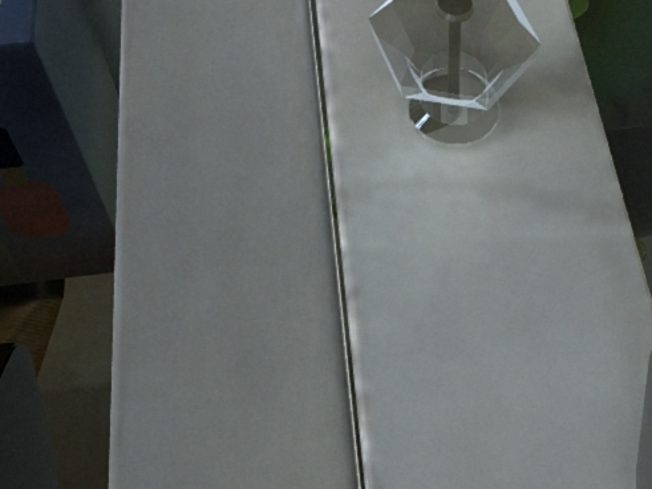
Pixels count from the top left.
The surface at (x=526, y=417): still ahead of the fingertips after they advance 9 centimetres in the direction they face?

no

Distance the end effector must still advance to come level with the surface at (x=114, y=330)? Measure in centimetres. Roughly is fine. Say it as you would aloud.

eight centimetres

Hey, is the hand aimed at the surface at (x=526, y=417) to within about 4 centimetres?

no

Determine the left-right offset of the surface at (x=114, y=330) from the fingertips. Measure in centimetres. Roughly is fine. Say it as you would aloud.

left: five centimetres

